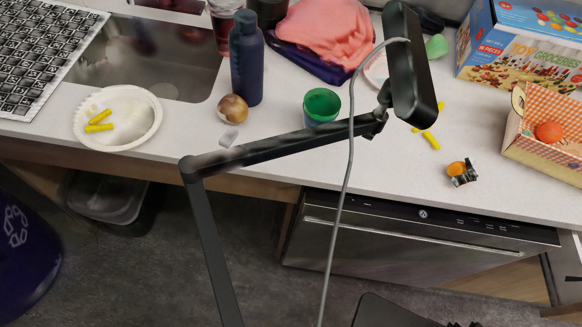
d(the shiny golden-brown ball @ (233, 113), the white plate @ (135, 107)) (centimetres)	23
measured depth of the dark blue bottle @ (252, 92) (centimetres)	74
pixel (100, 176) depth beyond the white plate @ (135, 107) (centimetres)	54
